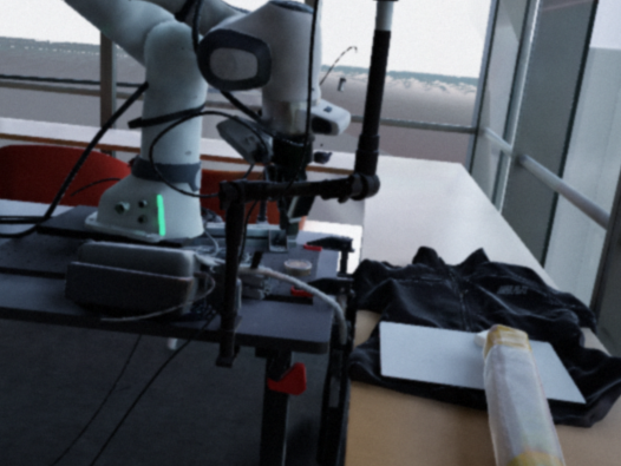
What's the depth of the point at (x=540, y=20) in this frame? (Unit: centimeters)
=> Approx. 214.3 centimetres
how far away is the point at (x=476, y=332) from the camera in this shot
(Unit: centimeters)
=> Approx. 117.2 centimetres
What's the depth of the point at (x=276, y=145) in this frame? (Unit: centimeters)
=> Approx. 96.4 centimetres
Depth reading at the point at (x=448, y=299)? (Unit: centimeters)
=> Approx. 130.7 centimetres
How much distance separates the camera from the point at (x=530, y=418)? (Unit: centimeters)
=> Approx. 77.6 centimetres
